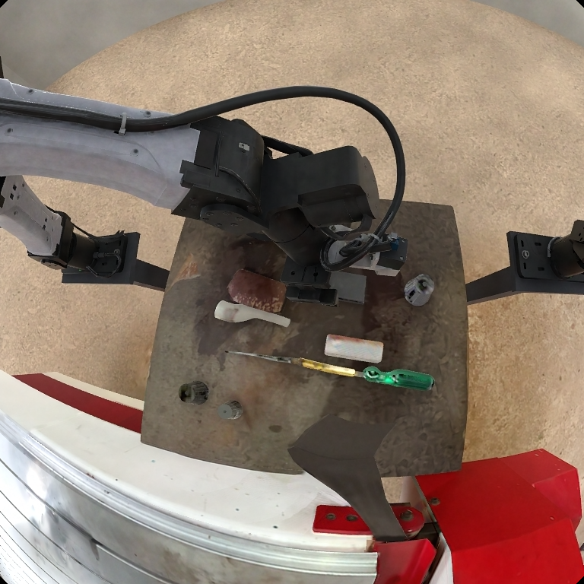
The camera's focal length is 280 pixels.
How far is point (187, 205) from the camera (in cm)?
19.4
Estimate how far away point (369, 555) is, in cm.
19.8
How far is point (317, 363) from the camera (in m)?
0.453
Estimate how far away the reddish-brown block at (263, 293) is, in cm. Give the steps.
True size ≈ 10.9 cm
Edges: (229, 282), (284, 300)
Size in the image = √((284 − 229)² + (300 − 282)²) = 58 px
Depth = focal length × true size ÷ size in the image = 280 × 10.9 ÷ 58 = 52.6 cm
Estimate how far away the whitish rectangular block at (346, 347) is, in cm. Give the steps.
True size ≈ 9.5 cm
Edges: (325, 344), (382, 353)
Size in the image = √((382 − 325)² + (353 − 344)²) = 58 px
Depth = focal length × true size ÷ size in the image = 280 × 9.5 ÷ 58 = 45.9 cm
